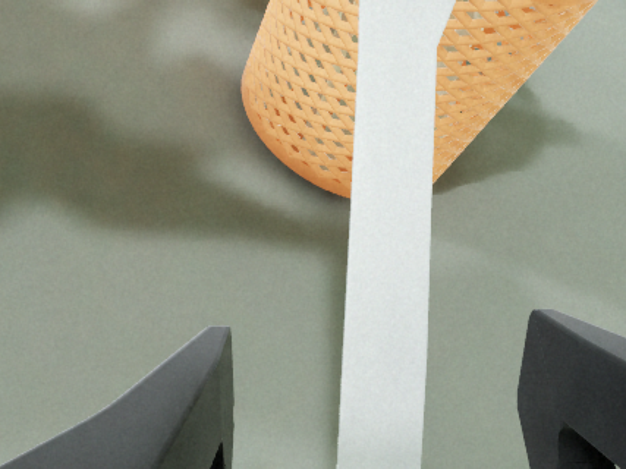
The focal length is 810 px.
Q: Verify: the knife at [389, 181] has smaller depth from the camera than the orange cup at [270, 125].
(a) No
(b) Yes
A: b
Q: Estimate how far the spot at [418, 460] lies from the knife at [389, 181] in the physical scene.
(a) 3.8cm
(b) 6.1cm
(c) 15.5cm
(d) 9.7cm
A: a
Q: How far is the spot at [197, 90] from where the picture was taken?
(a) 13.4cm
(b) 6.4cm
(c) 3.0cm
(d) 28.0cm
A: d
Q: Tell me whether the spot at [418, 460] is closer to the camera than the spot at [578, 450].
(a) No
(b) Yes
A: a
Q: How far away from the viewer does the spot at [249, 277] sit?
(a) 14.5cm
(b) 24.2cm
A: b
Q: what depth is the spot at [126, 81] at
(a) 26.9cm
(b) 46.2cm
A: a
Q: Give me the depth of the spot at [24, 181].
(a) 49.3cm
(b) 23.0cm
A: b
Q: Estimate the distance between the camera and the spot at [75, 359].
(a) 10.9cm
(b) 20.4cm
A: b
